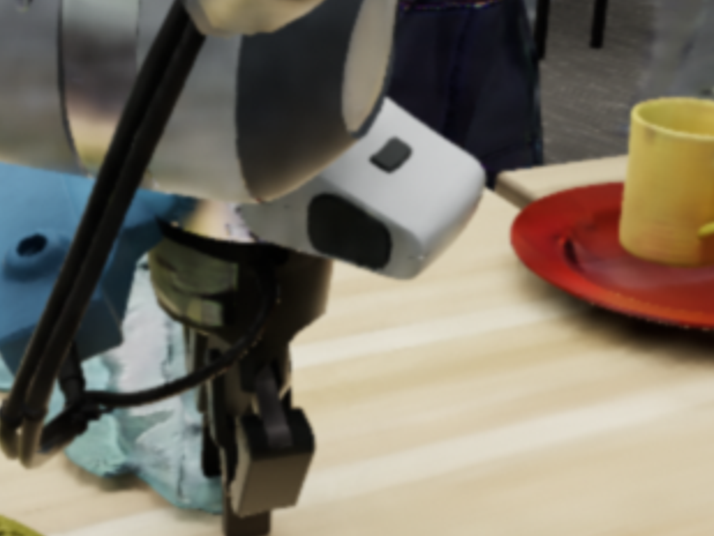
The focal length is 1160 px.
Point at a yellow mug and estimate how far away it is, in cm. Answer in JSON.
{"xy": [703, 202], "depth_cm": 79.6}
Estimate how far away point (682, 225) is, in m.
0.81
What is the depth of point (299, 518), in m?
0.56
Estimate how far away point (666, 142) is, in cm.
78.1
